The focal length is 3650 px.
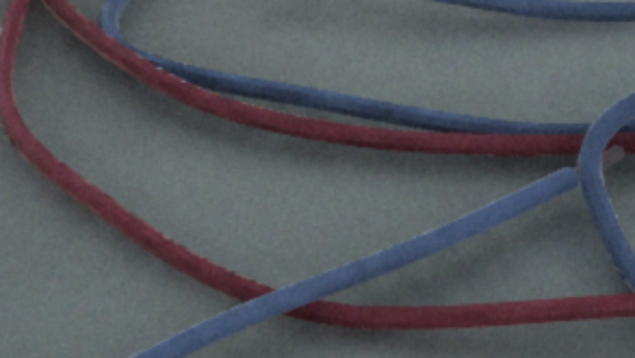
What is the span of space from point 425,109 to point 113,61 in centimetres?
5.2

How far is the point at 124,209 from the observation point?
50.0 cm

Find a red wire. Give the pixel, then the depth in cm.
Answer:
(553,309), 46.2 cm

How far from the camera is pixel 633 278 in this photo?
47.5 centimetres

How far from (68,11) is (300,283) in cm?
10.3

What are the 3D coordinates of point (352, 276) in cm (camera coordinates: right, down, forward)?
(0.4, 1.3, 47.3)

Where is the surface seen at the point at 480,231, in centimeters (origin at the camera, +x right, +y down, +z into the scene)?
(2.2, 0.7, 48.5)

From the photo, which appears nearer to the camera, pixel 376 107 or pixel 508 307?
pixel 508 307

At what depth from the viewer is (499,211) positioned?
48.7 cm

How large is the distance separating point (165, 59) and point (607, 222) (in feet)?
0.279

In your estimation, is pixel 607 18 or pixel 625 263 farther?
pixel 607 18

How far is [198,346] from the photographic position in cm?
46.1

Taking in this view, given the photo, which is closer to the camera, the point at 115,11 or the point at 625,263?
the point at 625,263

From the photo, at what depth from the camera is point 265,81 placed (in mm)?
531

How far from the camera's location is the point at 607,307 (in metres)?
0.461

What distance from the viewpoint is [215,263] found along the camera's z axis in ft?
1.597

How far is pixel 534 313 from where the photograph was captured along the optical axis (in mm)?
463
